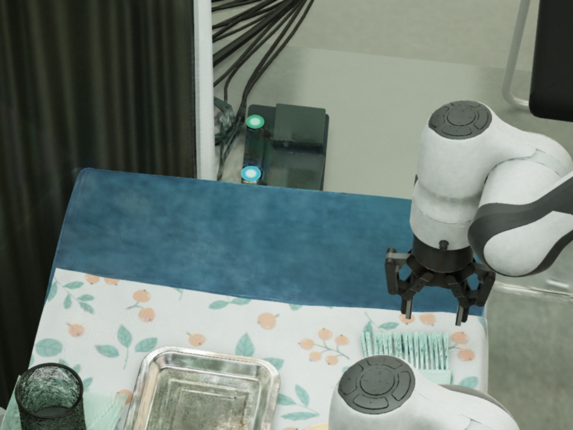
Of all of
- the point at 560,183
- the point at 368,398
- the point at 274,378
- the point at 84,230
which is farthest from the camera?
the point at 84,230

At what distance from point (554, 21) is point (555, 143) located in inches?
47.09

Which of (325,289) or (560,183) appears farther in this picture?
(325,289)

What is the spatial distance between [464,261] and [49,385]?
1.972 ft

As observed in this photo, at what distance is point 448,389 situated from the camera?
174.9cm

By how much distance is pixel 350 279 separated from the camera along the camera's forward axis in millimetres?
2624

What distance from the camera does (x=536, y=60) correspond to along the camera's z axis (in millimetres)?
3259

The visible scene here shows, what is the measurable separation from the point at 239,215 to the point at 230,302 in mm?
167

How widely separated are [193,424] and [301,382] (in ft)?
0.52

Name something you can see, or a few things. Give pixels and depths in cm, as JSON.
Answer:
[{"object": "mint green brush", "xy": [427, 374], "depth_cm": 251.0}, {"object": "black mesh pen holder", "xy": [66, 415], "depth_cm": 235.3}]

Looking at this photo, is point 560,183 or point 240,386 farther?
point 240,386

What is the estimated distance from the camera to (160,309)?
8.448 feet

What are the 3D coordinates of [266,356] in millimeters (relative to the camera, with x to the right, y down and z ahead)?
(-27, 190, 2534)

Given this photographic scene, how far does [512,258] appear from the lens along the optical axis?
207.9 cm

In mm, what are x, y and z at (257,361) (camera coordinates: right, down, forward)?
(-39, 195, 2503)

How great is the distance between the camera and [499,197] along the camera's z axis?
6.866 ft

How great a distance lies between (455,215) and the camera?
2.19 metres

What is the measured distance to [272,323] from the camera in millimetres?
2563
